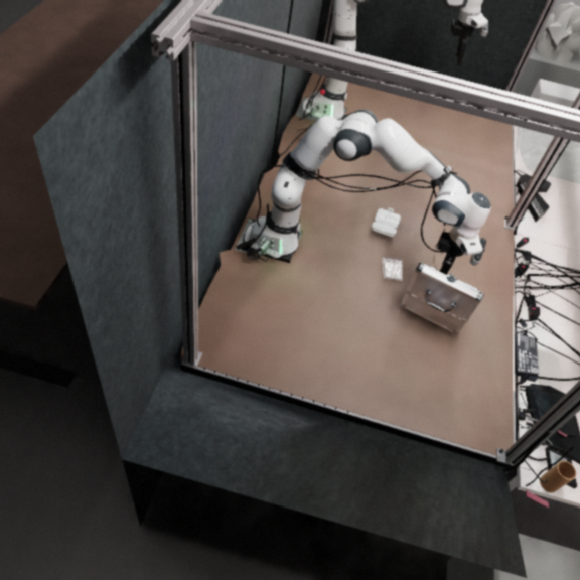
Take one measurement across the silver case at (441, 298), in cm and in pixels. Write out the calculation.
Real size ≈ 24.6 cm
Opposite edges: (409, 282), (472, 313)
Apparent size = √((472 - 409)² + (313 - 282)²) = 70 px
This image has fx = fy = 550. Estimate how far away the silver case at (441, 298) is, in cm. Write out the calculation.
Distance = focal length × real size / apparent size = 550 × 24.6 / 70 = 193.3 cm
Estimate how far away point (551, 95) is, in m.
3.16
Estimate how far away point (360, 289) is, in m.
2.23
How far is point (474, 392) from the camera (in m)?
2.00
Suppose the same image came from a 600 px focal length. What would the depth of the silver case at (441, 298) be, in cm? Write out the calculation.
Distance = focal length × real size / apparent size = 600 × 24.6 / 70 = 210.9 cm
